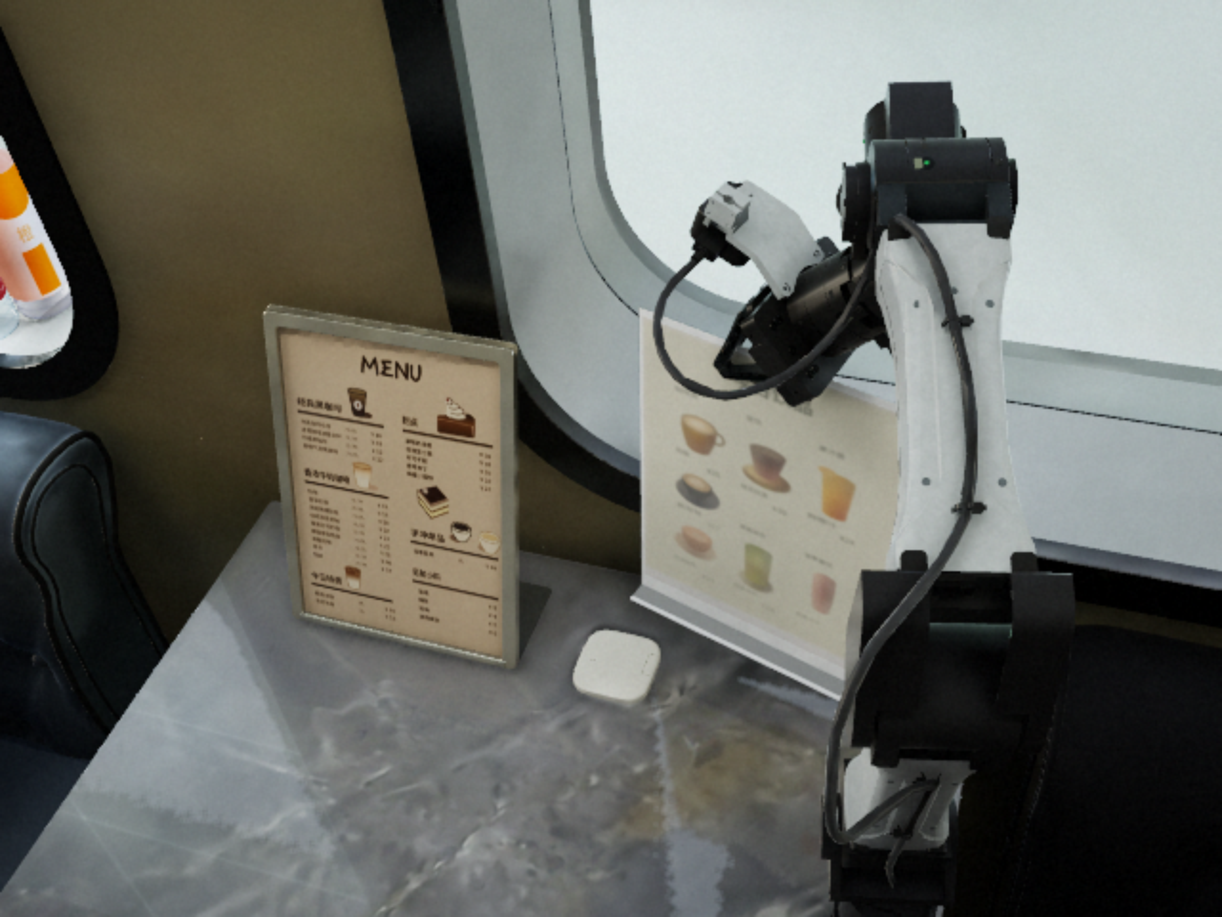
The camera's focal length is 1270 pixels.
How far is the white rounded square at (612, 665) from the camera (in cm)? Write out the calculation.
Actual size ~ 6.9 cm
Edges: (580, 654), (654, 679)
Size in pixels = sqrt((654 - 580)**2 + (679 - 654)**2) = 78 px
Distance from the camera = focal length * actual size / size in pixels = 1270 * 6.9 / 78 = 112.3 cm
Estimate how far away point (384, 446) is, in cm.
106.0
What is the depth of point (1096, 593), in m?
1.005
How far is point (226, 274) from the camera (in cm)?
107.6
